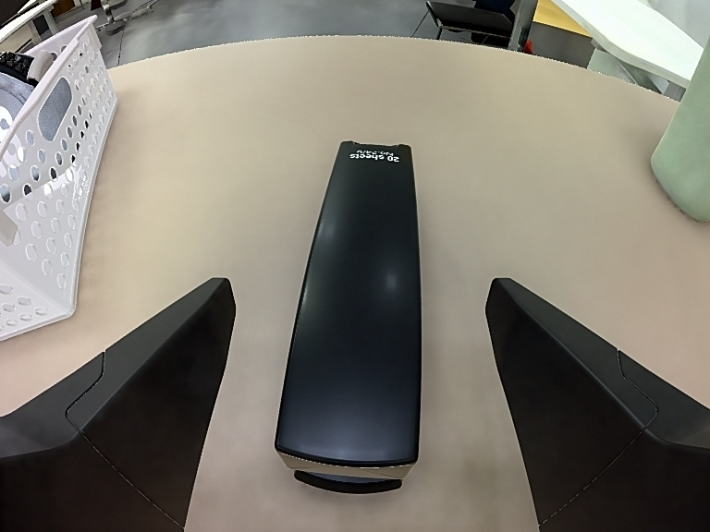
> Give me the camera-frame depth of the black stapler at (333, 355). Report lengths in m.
Somewhere near 0.068m.
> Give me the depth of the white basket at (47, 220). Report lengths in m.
Somewhere near 0.116m.
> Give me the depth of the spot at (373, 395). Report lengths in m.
Somewhere near 0.063m.
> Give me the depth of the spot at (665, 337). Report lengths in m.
Somewhere near 0.120m.
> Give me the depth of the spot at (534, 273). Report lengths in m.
Somewhere near 0.138m.
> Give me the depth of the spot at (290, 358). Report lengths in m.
Somewhere near 0.068m.
